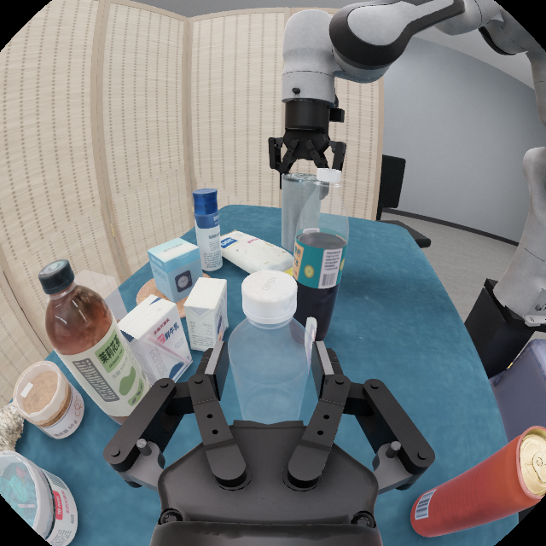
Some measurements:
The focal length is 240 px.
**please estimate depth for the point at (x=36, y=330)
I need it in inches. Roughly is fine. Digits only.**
21

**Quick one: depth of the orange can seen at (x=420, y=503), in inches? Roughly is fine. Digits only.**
5

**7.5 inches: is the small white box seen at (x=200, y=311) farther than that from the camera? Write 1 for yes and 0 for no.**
1

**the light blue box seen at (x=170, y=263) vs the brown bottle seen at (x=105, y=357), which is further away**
light blue box

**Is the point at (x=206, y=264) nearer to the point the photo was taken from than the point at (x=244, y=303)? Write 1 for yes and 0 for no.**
0

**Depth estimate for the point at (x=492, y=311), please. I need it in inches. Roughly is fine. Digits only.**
16

